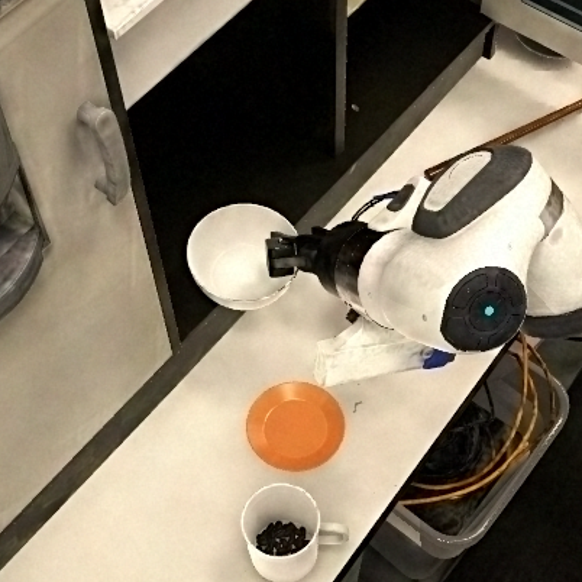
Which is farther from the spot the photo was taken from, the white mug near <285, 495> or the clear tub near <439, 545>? The clear tub is the farther one.
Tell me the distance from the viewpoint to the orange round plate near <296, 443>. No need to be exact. 1.16 metres.
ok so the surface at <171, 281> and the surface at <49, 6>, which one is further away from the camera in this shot The more distant is the surface at <171, 281>.
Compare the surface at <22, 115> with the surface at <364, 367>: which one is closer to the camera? It looks like the surface at <22, 115> is nearer.
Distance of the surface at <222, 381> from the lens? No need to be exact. Roughly 1.20 metres from the viewpoint.
